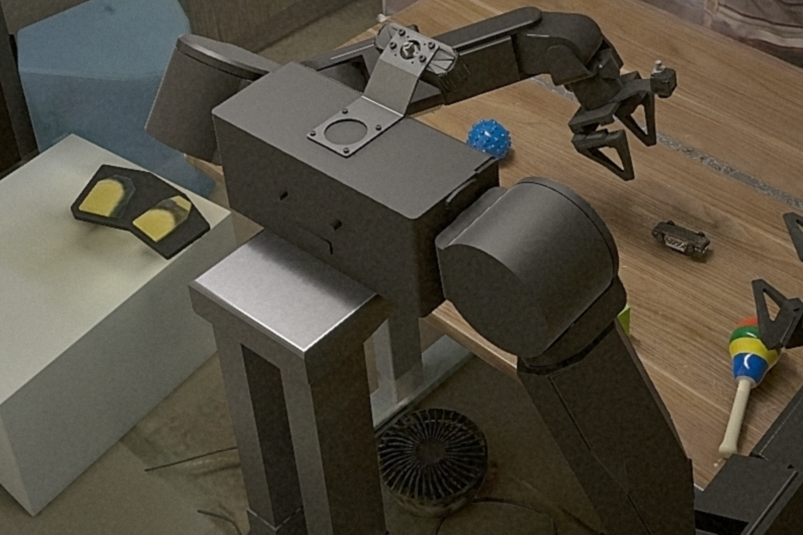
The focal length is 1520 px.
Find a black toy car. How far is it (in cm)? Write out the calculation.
Position in the image: (697, 246)
Opposite edges: (653, 228), (706, 248)
Span in pixels = sqrt((706 - 653)^2 + (248 - 228)^2) = 57 px
Real span: about 7.3 cm
Distance = focal length * real span / span in pixels = 1520 * 7.3 / 57 = 194.7 cm
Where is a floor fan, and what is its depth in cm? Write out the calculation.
Position in the image: (435, 451)
Opposite edges: (427, 408), (440, 518)
Span in pixels = sqrt((440 - 427)^2 + (518 - 408)^2) = 111 px
Real span: about 20.6 cm
Distance = focal length * real span / span in pixels = 1520 * 20.6 / 111 = 282.1 cm
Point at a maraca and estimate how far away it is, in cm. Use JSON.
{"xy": [744, 337], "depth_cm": 175.5}
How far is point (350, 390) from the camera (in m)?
1.424
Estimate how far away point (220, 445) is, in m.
2.918
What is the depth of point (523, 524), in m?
2.705
